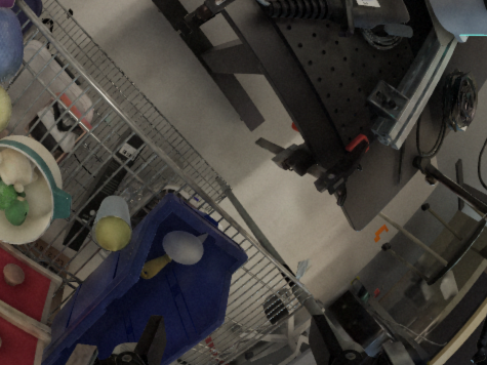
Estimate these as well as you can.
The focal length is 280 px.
- Are my fingertips within 0.23 m of the red drawer box @ [7, 269]?
- no
- Are my fingertips within 0.5 m of the green plush toy @ [16, 208]?
- yes
- Are my fingertips within 0.4 m of point [48, 362]?
- yes
